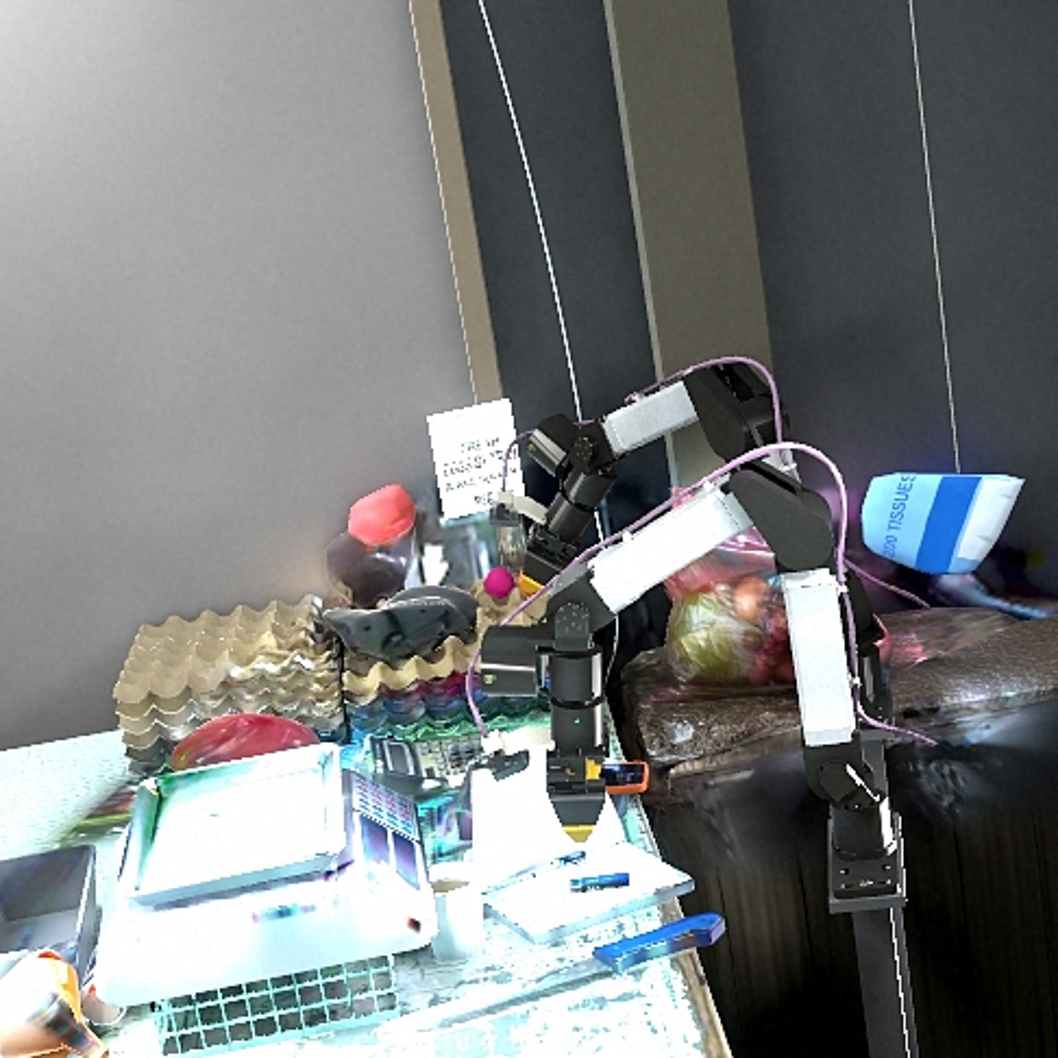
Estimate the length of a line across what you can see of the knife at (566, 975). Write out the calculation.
Actual span ≈ 34.2 cm
Opposite edges: (412, 1027), (724, 923)
Apparent span = sqrt((724 - 412)^2 + (1027 - 923)^2) = 329 px
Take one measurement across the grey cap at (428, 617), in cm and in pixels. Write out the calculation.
Actual span ≈ 20.1 cm
Opposite edges: (342, 642), (478, 604)
Apparent span = sqrt((478 - 342)^2 + (642 - 604)^2) = 141 px
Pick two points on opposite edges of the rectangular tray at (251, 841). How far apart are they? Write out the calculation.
Actual span ≈ 22.1 cm
Opposite edges: (124, 846), (341, 803)
Apparent span = sqrt((341 - 124)^2 + (846 - 803)^2) = 221 px
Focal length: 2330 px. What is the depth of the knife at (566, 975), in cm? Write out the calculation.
Distance = focal length * actual span / apparent span = 2330 * 34.2 / 329 = 242.2 cm
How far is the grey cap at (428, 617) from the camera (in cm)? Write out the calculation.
Distance = focal length * actual span / apparent span = 2330 * 20.1 / 141 = 332.1 cm
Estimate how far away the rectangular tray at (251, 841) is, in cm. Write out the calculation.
Distance = focal length * actual span / apparent span = 2330 * 22.1 / 221 = 233.0 cm
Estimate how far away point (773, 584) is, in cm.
316.8
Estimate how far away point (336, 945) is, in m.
2.27
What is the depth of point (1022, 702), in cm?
316.7
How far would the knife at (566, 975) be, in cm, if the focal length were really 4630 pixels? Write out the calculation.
Distance = focal length * actual span / apparent span = 4630 * 34.2 / 329 = 481.3 cm
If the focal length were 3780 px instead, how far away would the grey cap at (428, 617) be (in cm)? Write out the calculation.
Distance = focal length * actual span / apparent span = 3780 * 20.1 / 141 = 538.9 cm
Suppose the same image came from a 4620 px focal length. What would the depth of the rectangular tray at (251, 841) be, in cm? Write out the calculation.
Distance = focal length * actual span / apparent span = 4620 * 22.1 / 221 = 462.0 cm
